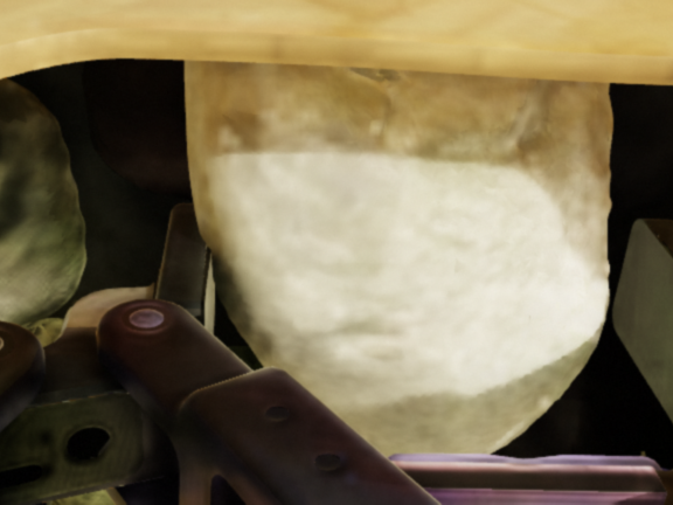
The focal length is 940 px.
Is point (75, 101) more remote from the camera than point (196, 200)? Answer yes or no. Yes.
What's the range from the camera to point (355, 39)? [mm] About 98 millimeters.
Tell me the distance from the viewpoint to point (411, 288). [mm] About 134 millimeters.
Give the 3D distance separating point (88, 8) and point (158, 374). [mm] About 40 millimeters.
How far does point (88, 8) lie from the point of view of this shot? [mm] About 97 millimeters.
